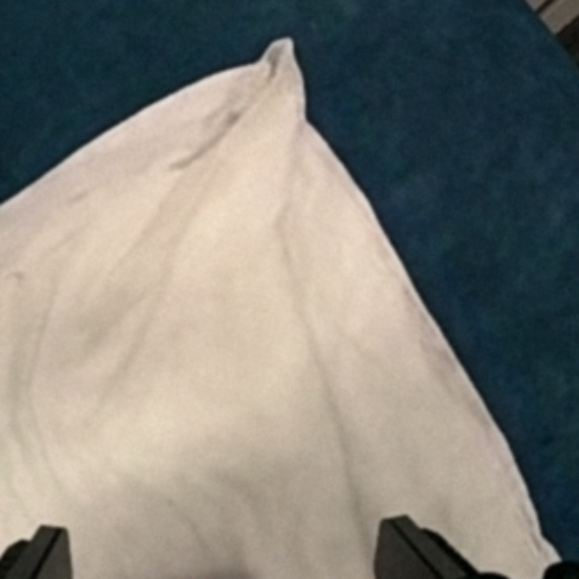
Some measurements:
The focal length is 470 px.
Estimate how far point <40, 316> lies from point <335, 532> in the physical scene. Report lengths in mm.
180

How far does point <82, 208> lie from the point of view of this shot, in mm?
200

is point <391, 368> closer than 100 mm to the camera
no

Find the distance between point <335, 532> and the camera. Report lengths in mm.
219

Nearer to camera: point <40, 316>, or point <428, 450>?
point <40, 316>

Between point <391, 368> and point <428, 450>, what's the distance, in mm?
50

